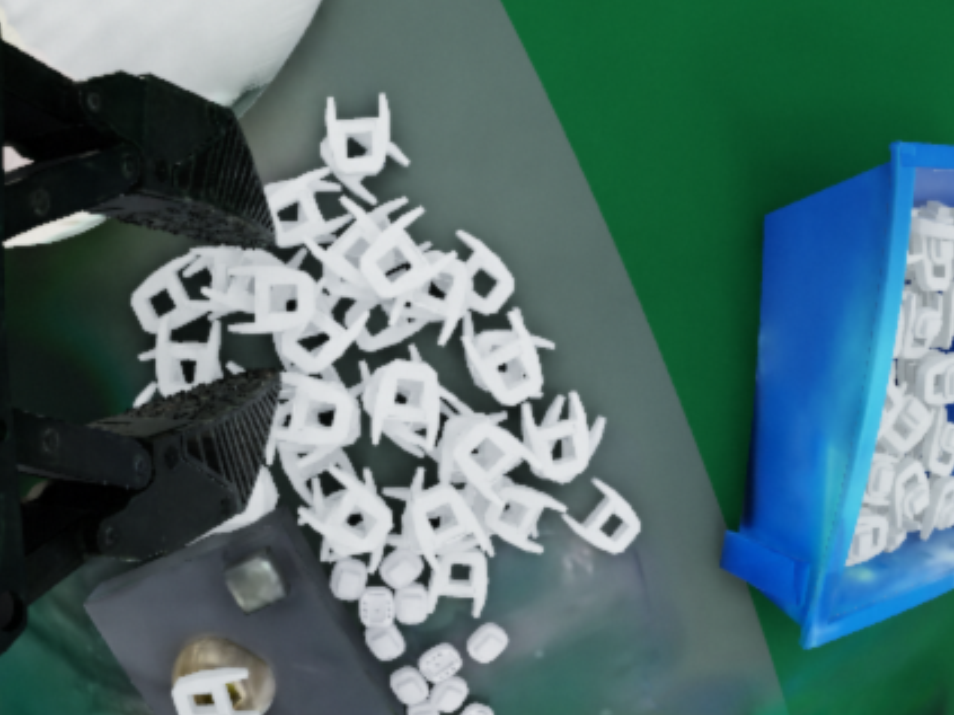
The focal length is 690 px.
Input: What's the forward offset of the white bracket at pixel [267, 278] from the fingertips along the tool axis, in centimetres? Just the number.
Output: 2.0
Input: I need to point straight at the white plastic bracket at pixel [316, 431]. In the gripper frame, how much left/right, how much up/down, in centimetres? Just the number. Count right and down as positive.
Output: +0.7, +4.2
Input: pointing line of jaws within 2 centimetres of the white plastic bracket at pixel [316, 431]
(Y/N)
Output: N
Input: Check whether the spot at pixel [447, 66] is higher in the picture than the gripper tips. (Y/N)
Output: Y
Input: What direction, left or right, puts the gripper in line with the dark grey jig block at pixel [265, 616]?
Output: left
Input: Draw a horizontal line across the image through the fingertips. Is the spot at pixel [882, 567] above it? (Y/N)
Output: N
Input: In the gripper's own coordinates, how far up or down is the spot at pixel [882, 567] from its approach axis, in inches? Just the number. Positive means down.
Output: +4.6
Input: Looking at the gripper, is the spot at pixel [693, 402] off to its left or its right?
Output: right
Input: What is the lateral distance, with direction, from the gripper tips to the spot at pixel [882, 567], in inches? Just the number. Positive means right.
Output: +9.4
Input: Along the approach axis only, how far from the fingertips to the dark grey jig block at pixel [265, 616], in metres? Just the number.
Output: 0.023
